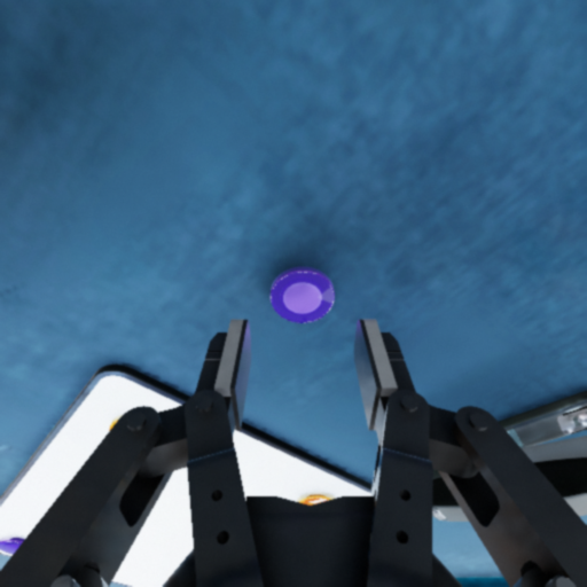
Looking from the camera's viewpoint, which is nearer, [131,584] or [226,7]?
[226,7]

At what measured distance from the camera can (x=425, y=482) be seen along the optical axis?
3.42 inches

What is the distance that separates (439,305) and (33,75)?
0.19 m

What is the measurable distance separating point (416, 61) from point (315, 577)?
148mm

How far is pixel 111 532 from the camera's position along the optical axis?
0.09m

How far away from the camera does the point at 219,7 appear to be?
11.5 cm

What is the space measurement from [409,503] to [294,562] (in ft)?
0.09

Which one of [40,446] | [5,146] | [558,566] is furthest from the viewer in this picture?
[40,446]

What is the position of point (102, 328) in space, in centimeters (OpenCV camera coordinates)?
(-9.8, 1.8, 19.2)

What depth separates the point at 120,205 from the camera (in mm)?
153

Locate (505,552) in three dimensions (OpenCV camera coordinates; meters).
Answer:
(0.053, 0.065, 0.094)

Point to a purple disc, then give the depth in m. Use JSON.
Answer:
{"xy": [298, 294], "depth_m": 0.170}

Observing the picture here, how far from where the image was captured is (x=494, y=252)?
6.51 inches

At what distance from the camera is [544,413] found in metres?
0.22

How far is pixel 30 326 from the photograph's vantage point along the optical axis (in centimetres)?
19.1

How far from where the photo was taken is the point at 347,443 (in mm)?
250

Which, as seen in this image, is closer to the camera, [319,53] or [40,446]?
[319,53]

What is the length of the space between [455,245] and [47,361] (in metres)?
0.22
